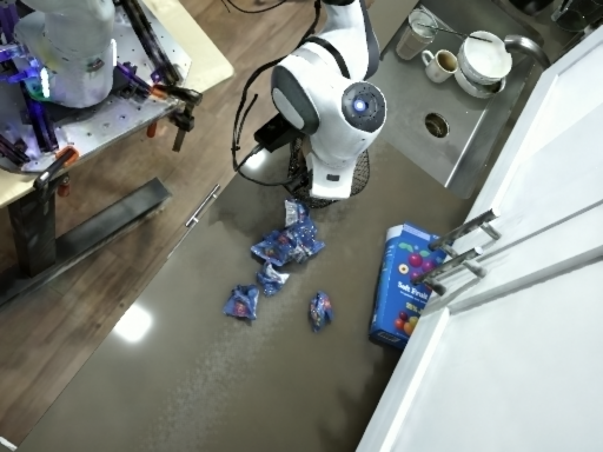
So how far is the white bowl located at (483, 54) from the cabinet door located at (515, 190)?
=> 46.8 in
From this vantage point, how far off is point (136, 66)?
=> 48.0 in
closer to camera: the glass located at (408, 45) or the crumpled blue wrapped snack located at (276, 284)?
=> The crumpled blue wrapped snack
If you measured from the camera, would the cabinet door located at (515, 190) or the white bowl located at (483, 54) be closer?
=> The cabinet door
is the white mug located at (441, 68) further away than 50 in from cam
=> Yes
